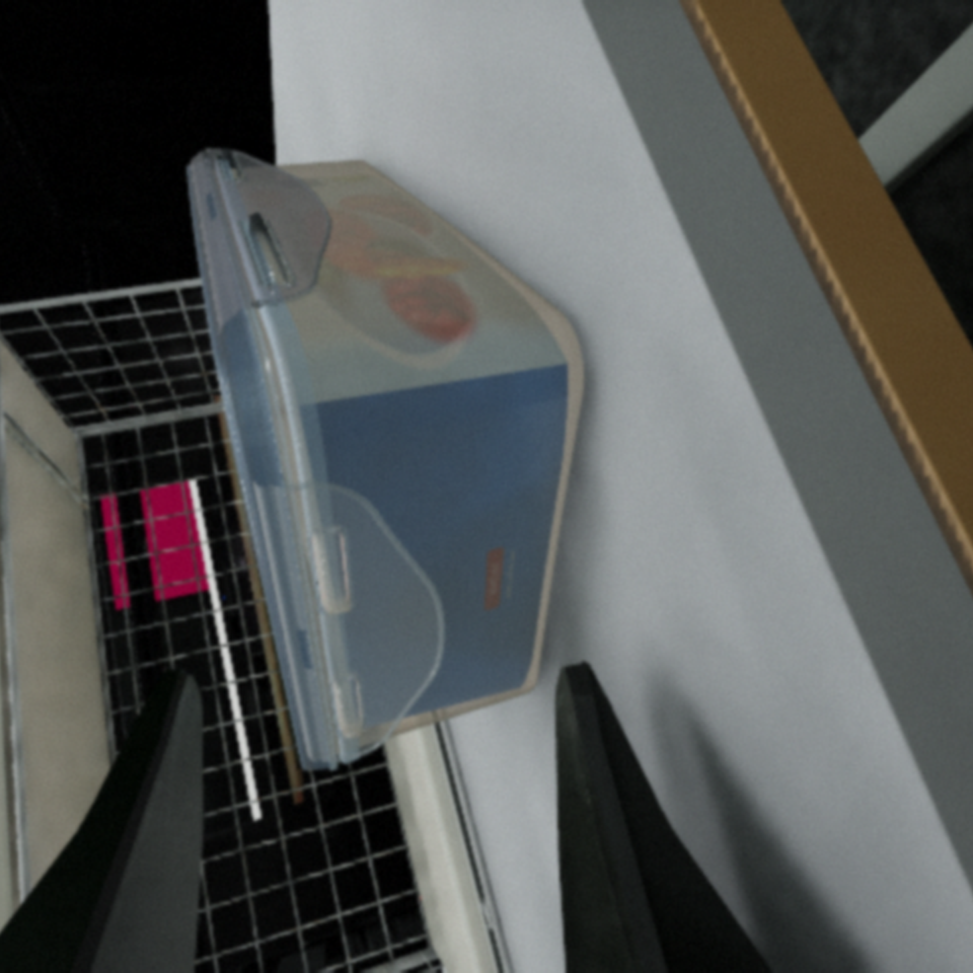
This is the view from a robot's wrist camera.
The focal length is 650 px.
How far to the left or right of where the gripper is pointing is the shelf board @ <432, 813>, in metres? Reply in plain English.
The lateral offset of the shelf board @ <432, 813> from the gripper fingertips is 0.018 m right.
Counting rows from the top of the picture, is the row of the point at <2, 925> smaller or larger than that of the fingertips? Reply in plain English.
The row number is larger for the point at <2, 925>.
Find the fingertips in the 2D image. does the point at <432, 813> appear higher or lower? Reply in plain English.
The point at <432, 813> is lower in the 2D image.
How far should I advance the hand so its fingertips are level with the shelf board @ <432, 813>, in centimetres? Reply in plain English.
In the pointing direction, the distance still to close between the jaws and the shelf board @ <432, 813> is 6.7 cm.
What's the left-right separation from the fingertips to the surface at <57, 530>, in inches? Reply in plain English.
The TCP must translate sideways to align with the surface at <57, 530>, by 8.2 in left.
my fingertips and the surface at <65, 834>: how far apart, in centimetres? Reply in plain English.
The separation between the fingertips and the surface at <65, 834> measures 29.1 cm.
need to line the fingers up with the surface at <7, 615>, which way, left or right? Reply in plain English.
For alignment with the surface at <7, 615>, the direction of travel is left.
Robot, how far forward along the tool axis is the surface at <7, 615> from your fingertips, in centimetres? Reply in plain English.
For the fingertips to be even with the surface at <7, 615>, the arm must advance 12.4 cm.
